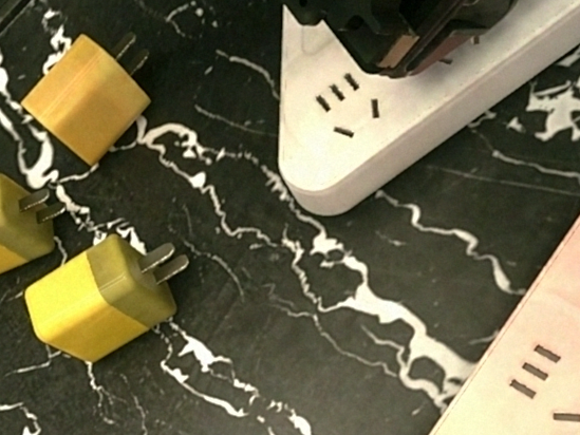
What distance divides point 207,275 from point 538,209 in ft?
0.424

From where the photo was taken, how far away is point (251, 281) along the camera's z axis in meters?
0.313

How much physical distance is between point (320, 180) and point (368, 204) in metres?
0.033

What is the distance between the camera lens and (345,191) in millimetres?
292

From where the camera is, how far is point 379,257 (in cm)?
29.8

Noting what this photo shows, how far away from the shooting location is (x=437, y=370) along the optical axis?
272 millimetres

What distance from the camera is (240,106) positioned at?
0.353 metres

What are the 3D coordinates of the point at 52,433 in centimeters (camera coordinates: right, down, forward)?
(-10.0, 9.1, 31.4)

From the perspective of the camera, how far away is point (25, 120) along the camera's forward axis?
39.9 centimetres

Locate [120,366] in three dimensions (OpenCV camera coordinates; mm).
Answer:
(-71, 63, 317)

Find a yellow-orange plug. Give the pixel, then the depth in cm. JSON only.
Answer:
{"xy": [70, 101], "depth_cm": 33.6}

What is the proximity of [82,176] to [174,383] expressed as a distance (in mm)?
120

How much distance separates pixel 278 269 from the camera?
0.311m

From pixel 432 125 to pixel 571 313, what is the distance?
0.281 ft

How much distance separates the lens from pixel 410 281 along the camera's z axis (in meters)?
0.290
